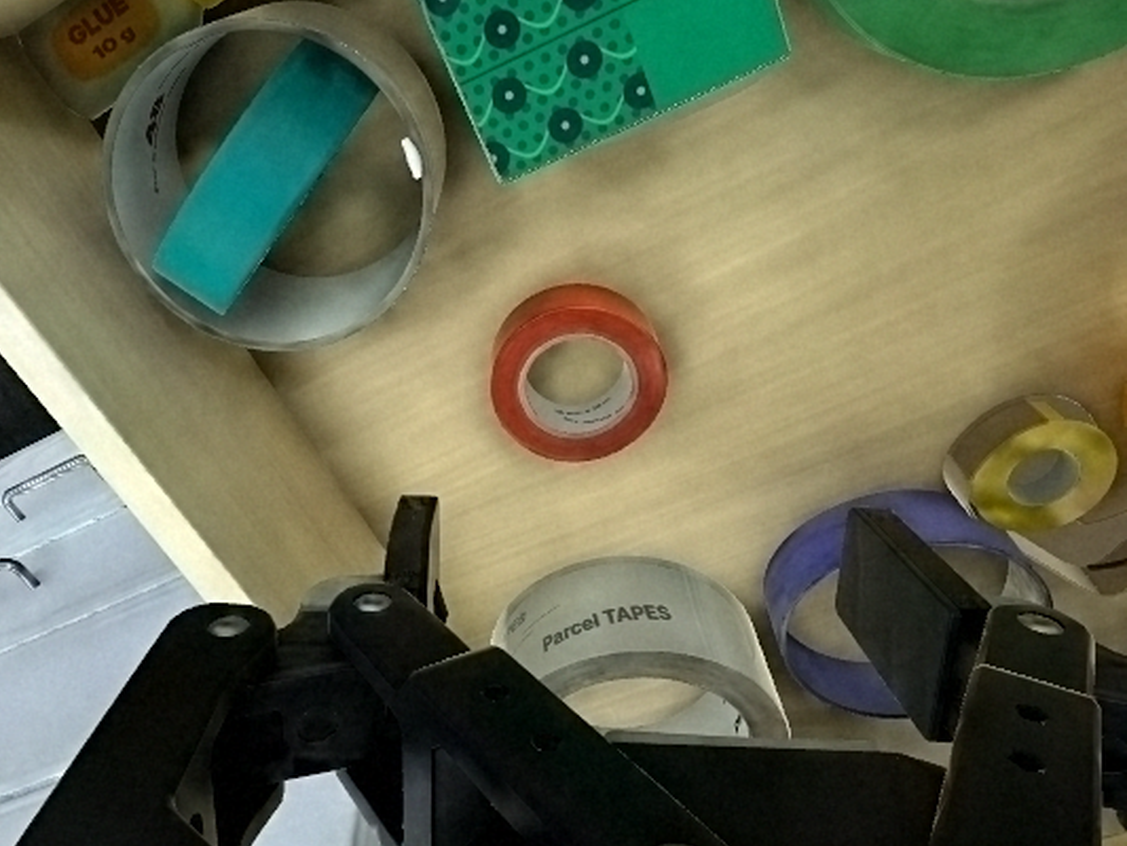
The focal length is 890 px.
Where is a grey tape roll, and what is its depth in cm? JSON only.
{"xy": [136, 168], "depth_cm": 22.9}
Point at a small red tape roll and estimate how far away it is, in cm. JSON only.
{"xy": [519, 407], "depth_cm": 27.2}
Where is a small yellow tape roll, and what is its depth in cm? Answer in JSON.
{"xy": [1041, 436], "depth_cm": 27.4}
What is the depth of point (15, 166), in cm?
21.6
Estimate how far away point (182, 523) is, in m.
0.222
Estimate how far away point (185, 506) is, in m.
0.223
